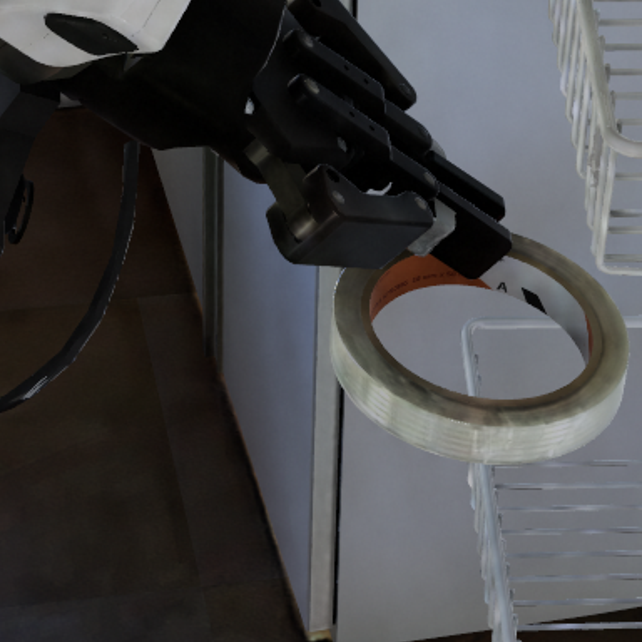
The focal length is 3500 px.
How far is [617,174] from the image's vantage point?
1061 mm

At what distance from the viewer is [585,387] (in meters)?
1.177

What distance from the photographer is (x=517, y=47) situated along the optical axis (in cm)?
208.0

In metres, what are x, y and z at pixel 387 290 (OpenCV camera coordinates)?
(0.023, -0.011, 1.218)

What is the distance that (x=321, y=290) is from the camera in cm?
216.8

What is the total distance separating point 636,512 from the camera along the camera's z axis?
236.0cm

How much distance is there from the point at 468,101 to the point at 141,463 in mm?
522

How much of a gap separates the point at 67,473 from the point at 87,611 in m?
0.136

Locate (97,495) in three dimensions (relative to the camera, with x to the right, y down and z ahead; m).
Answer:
(-0.158, 0.124, 2.484)

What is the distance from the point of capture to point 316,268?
2.157 metres

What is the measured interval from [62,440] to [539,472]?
15.46 inches

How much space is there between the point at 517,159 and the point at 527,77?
0.203 feet

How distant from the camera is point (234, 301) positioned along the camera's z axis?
97.08 inches

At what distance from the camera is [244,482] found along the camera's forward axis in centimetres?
250.0

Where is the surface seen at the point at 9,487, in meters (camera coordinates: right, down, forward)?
(-0.222, 0.118, 2.487)

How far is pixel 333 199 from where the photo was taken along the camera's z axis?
3.709 feet

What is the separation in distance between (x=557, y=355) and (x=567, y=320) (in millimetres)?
1034
